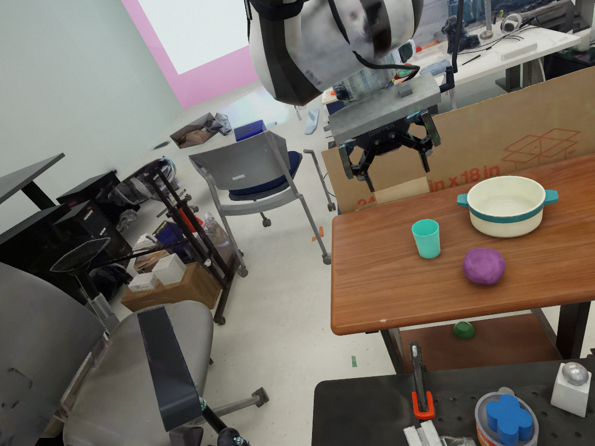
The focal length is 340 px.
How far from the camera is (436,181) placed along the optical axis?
82.3 cm

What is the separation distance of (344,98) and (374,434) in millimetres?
485

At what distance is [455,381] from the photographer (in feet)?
1.691

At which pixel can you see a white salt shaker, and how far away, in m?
(579, 381), 0.392 m

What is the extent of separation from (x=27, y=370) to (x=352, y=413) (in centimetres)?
98.2

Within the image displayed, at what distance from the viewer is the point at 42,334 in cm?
103.6

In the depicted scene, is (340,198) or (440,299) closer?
(440,299)

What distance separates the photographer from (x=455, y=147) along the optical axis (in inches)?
30.73

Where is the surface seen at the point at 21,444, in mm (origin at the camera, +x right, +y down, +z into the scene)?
(-737, 593, 908)

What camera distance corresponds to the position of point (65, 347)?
1.081m

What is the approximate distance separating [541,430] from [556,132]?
0.615 m

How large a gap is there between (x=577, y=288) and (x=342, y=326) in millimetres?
365

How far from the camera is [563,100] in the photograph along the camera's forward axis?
2.334ft

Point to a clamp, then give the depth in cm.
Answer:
(424, 412), 47.7 cm

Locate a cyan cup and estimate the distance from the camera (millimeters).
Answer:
(426, 244), 632 millimeters

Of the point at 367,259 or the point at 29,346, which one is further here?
the point at 29,346

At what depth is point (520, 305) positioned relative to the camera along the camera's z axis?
53.0 cm

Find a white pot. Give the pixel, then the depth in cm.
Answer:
(508, 196), 69.5 cm

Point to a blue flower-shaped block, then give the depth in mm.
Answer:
(509,432), 364 mm

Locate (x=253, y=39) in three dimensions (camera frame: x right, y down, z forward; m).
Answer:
(-0.042, -0.175, 0.323)

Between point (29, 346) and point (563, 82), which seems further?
point (29, 346)

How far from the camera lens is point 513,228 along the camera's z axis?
1.995 ft
